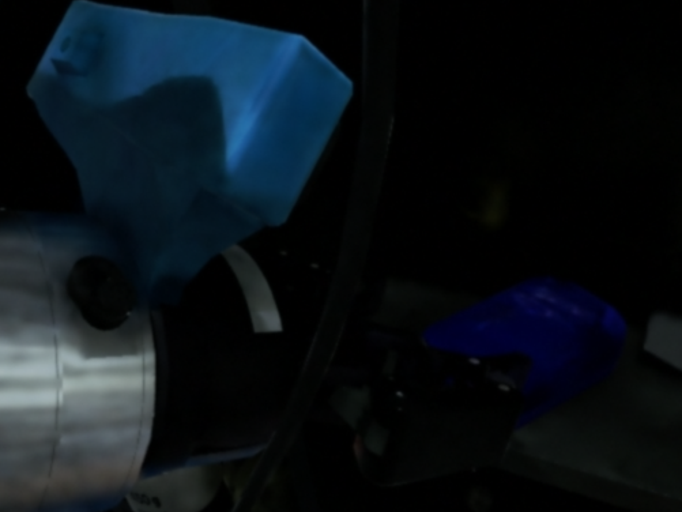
I'm wondering how far the blue soap box at (543, 407) is from the yellow rounded cylinder at (473, 183).
Around 15.8 cm.

Camera-wise, the yellow rounded cylinder at (473, 183) or the blue soap box at (543, 407), which is closer?
The blue soap box.

i need the depth for point (453, 44)
Around 42.4 cm.

